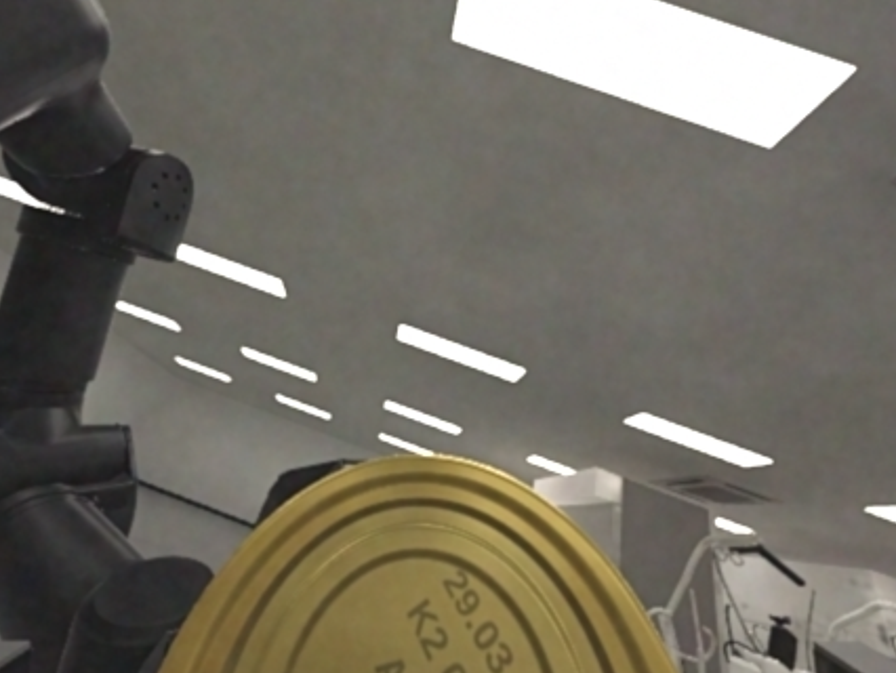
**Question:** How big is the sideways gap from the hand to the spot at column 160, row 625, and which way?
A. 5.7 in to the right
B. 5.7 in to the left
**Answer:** B.

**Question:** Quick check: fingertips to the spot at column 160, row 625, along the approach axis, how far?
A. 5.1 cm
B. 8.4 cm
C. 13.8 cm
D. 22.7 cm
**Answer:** C.

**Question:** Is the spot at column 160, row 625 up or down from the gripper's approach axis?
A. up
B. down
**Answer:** B.

